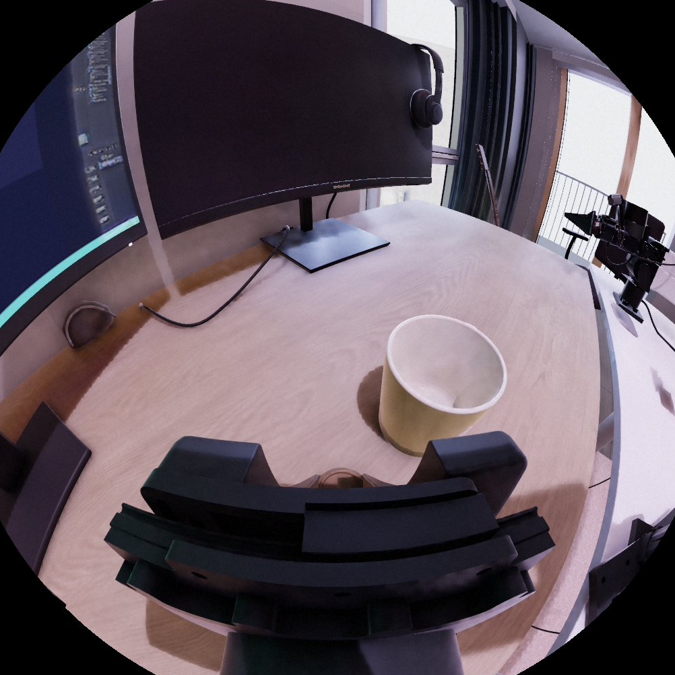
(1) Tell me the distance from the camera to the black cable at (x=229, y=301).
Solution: 32.1 centimeters
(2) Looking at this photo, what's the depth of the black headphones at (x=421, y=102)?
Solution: 33.2 centimeters
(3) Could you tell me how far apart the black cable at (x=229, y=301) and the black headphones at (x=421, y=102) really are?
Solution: 48.5 centimeters
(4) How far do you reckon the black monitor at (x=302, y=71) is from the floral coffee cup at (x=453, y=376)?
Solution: 41.3 centimeters
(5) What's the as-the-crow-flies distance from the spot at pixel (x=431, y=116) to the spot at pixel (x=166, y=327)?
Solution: 56.8 centimeters
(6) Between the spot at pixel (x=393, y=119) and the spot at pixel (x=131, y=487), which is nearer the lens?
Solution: The spot at pixel (x=131, y=487)
